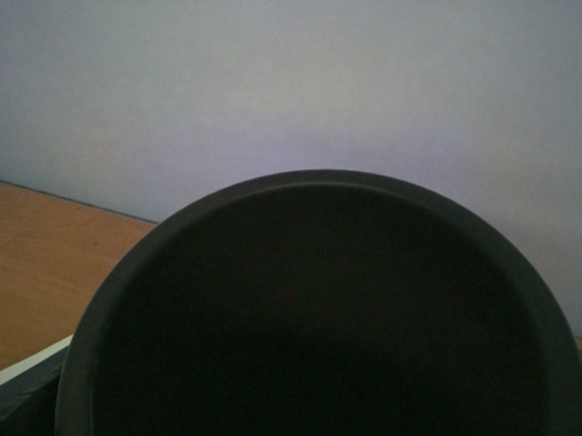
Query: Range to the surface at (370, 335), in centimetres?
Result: 11.8 centimeters
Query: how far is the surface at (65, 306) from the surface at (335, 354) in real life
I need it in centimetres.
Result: 30.7 centimeters
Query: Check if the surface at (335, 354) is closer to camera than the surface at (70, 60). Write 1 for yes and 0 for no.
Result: 1
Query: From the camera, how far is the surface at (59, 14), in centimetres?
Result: 33.4 centimeters
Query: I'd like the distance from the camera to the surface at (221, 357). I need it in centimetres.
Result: 12.0 centimeters
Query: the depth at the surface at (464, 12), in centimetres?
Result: 22.9 centimeters
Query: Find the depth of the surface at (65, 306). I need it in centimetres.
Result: 36.0 centimeters
